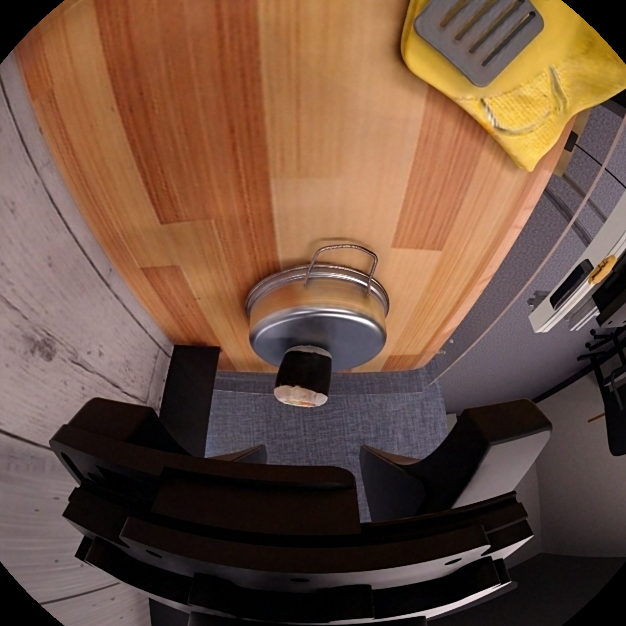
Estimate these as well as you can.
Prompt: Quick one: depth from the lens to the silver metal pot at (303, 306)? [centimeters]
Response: 13.9

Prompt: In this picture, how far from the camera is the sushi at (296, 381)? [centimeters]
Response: 15.1

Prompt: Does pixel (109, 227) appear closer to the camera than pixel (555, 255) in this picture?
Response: yes

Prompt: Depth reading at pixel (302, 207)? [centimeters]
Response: 11.9

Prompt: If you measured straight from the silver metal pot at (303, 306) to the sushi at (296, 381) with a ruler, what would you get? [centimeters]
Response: 4.4

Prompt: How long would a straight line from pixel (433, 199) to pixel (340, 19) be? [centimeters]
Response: 8.7

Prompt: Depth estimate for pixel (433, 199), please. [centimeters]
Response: 11.2

